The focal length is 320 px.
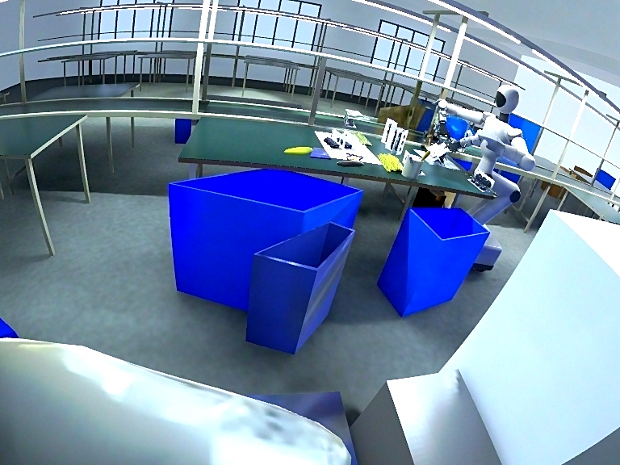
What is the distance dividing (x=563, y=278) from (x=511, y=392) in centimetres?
34.8

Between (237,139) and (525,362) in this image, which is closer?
(525,362)

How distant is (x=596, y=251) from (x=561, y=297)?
0.14 m

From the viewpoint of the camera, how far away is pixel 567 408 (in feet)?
1.63

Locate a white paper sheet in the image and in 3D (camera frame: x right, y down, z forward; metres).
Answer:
[360, 151], at (0.323, -0.519, 1.996)

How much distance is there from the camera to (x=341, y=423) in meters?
0.97

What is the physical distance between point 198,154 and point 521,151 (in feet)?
5.91

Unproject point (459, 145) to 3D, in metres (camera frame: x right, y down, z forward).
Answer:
(0.909, -0.527, 1.758)

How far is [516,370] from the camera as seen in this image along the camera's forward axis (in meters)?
0.69

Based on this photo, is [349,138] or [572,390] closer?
[572,390]

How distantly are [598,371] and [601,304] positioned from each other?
14.8 centimetres

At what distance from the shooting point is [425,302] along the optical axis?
1.91m

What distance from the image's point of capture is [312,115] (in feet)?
7.23

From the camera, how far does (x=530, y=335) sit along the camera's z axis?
0.66 meters

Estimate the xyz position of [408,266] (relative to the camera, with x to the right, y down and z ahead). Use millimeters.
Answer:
(572, 195, 1807)

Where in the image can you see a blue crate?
(432, 278)

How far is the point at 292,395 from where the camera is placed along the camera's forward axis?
1.03 m

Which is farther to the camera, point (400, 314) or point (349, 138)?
point (349, 138)

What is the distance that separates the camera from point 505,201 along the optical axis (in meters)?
2.21
